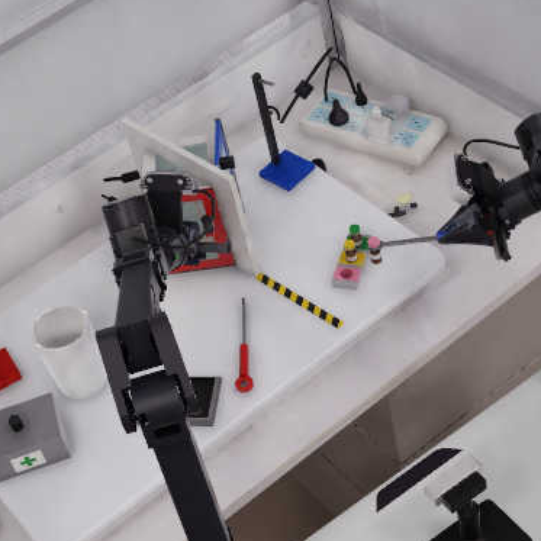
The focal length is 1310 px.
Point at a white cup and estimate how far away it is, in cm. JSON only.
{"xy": [67, 338], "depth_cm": 190.6}
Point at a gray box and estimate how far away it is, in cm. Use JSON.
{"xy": [22, 450], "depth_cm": 179.3}
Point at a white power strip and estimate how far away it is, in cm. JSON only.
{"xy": [411, 134], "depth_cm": 218.6}
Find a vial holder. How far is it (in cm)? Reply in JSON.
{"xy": [350, 274], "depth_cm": 195.1}
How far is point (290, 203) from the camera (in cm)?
209.1
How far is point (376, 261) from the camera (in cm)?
186.8
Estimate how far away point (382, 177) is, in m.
2.17
